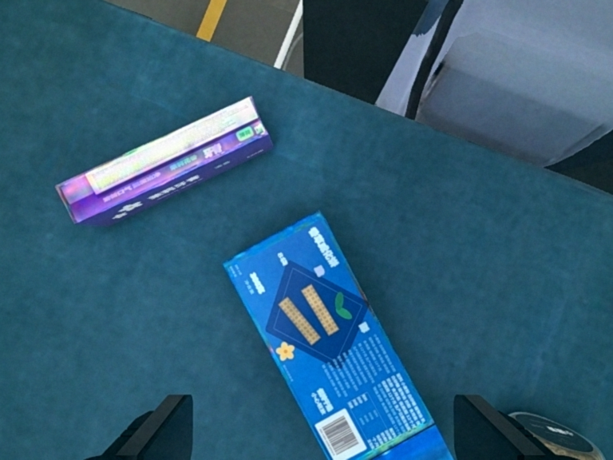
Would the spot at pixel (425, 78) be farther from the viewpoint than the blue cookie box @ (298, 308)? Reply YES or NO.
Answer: YES
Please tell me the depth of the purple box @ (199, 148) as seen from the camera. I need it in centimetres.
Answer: I'd say 33.0 centimetres.
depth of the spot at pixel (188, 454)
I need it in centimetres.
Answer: The camera is 11.9 centimetres from the spot at pixel (188, 454).
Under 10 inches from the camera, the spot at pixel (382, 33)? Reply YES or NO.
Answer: NO
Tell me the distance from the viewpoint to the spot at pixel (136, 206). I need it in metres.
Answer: It's roughly 0.361 metres from the lens.
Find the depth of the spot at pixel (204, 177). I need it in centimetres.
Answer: 37.2 centimetres, roughly.
